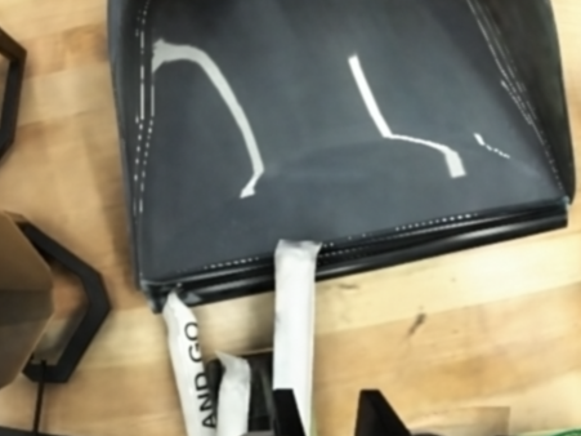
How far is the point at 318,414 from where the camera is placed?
24.2cm

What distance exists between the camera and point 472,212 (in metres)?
0.260

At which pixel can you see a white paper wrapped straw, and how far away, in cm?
(285, 370), 21.6 cm

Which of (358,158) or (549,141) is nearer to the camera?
(358,158)

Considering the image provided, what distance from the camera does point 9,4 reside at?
10.22 inches

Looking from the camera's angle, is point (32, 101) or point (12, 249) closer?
point (12, 249)

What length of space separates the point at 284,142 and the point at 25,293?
14.2cm

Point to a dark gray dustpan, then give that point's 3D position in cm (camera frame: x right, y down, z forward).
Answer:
(250, 72), at (-2.0, -7.4, 25.8)

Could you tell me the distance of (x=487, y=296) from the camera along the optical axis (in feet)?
0.852

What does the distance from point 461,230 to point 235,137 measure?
4.84 inches

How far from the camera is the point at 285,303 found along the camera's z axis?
220mm

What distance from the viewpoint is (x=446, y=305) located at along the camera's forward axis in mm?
257

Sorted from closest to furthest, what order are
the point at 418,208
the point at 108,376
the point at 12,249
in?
1. the point at 12,249
2. the point at 108,376
3. the point at 418,208

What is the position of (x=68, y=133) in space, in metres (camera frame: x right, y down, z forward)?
(-0.114, -0.045, 0.251)

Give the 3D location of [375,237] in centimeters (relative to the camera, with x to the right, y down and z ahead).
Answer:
(4.1, 0.9, 25.2)

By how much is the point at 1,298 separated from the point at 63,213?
0.410ft

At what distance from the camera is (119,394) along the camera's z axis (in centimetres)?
23.4

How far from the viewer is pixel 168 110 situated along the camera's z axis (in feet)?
0.834

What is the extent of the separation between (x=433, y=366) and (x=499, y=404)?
4.5 cm
